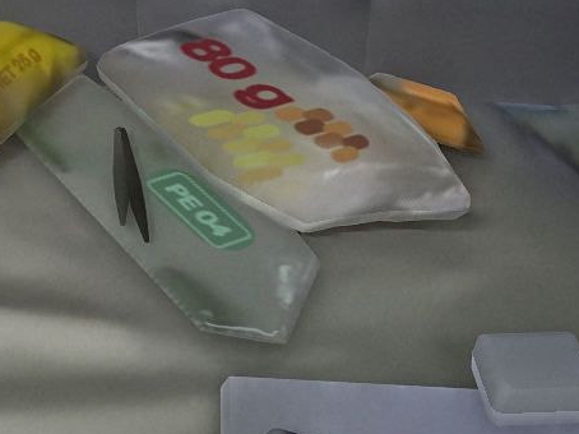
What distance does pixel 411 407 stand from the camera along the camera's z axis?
0.42 m

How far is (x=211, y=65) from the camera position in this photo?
56.4cm

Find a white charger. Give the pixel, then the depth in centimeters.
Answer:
(536, 360), 41.9 centimeters

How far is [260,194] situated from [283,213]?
0.056 ft

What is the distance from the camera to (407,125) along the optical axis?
20.21 inches

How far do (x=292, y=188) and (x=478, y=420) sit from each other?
0.523 ft

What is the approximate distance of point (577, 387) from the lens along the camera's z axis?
408mm

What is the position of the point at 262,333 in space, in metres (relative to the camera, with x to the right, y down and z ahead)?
(-0.013, 0.057, 0.465)

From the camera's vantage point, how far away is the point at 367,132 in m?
0.50

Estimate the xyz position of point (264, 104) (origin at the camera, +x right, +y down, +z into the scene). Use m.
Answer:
(-0.014, -0.063, 0.530)

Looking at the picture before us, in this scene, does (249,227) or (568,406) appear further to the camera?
(249,227)

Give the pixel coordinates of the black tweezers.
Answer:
[123,147]

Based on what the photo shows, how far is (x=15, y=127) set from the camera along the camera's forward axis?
1.868 feet

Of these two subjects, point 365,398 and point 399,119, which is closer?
point 365,398

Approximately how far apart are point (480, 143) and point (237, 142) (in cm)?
16.1

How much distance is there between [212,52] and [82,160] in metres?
0.10

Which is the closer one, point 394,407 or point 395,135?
point 394,407

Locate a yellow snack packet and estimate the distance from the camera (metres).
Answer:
(4, 68), 0.573 metres

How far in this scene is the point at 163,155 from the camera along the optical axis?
0.57 m

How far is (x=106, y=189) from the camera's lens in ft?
1.78
